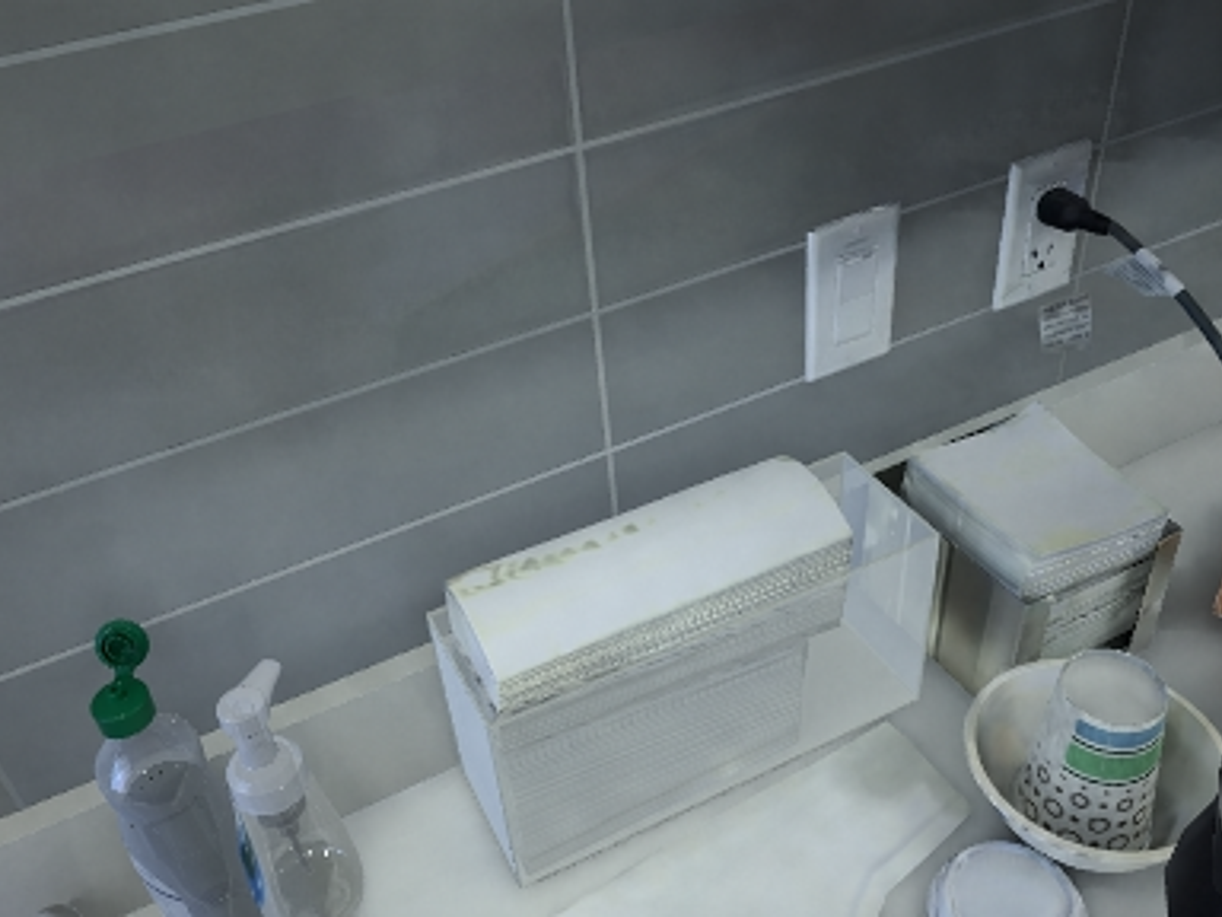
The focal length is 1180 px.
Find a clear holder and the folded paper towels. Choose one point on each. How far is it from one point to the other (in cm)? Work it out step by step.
Clear holder: at (733, 689), depth: about 73.0 cm
Folded paper towels: at (752, 517), depth: about 70.9 cm
Difference across the image: about 10.8 cm
Depth difference = 73.0 - 70.9 = 2.1 cm
Straight-line distance = sqrt(difference across the image^2 + depth difference^2) = sqrt(10.8^2 + 2.1^2) = 11.0 cm
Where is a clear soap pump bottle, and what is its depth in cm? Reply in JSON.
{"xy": [278, 810], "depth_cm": 66.2}
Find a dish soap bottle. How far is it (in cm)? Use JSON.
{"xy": [170, 826], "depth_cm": 61.9}
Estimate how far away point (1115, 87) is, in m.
0.803
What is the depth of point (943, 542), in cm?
80.7
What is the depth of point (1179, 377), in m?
0.992
